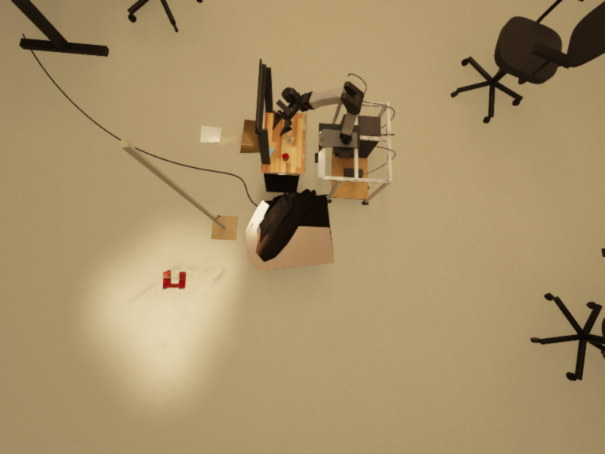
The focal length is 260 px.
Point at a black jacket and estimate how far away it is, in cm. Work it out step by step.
Position in the image: (271, 232)
Endpoints: (260, 257), (297, 191)
Apparent size = sqrt((297 - 260)^2 + (257 - 191)^2) = 76 px
Physical size: about 43.9 cm
Depth = focal length * physical size / apparent size = 260 * 43.9 / 76 = 150.2 cm
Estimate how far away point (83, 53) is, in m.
2.146
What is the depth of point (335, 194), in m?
1.946
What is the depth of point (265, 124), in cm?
160.1
